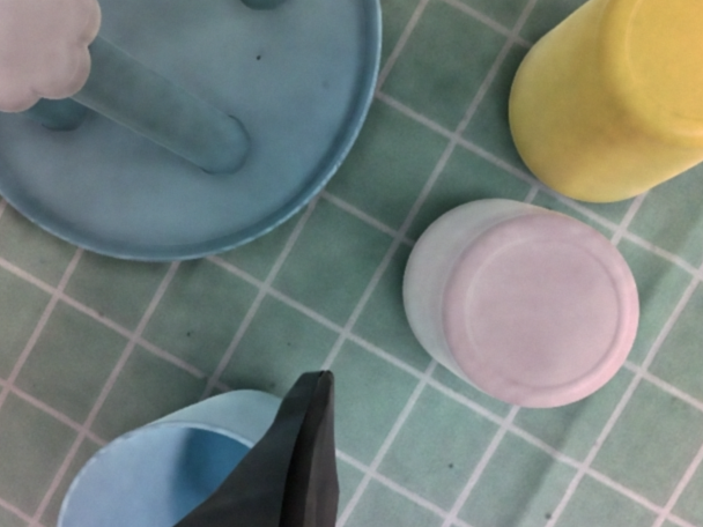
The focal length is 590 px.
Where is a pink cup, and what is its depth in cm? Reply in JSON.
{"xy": [503, 281], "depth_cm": 16.8}
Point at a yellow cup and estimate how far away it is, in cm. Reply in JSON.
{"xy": [637, 119], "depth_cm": 16.6}
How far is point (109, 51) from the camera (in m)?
0.139
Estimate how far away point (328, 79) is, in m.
0.246
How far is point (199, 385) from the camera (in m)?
0.257
